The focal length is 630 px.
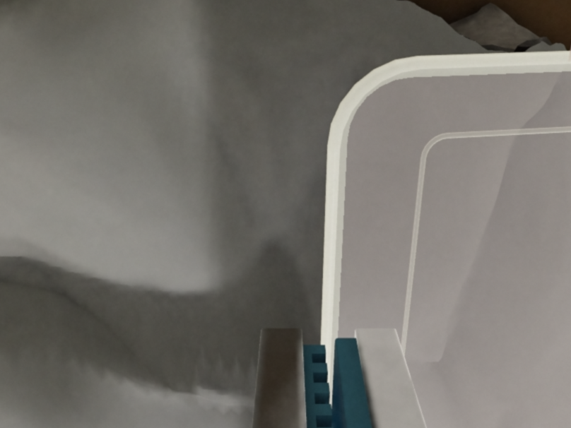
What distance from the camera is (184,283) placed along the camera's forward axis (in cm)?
15.5

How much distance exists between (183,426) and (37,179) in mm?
68

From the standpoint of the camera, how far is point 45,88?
0.12m

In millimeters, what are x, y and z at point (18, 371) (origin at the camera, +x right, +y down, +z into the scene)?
(-61, 36, 143)

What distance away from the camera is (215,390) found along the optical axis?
0.497 feet

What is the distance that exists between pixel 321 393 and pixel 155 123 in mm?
73

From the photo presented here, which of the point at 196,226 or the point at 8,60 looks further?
the point at 196,226

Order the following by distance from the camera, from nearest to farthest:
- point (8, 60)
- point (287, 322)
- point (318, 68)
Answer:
point (8, 60), point (318, 68), point (287, 322)

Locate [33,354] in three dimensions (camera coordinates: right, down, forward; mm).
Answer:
(-58, 33, 145)

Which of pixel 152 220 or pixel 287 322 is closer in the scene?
pixel 152 220

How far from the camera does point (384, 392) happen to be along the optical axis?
3.10 inches

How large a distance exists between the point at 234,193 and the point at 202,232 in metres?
0.01

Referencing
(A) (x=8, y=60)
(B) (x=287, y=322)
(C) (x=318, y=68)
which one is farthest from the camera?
(B) (x=287, y=322)

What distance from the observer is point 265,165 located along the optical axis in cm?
15.0

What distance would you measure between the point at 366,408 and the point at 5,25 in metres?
0.09

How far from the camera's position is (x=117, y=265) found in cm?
15.0

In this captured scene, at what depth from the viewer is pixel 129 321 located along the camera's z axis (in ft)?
0.51

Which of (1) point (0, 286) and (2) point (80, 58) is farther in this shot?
(1) point (0, 286)

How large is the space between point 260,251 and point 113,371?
0.05 m

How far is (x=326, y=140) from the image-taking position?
0.15 m

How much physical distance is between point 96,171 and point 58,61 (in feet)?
0.07

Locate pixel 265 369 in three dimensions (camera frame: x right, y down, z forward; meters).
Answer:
(-0.003, 0.020, 0.083)

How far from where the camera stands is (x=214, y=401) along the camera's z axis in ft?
0.50
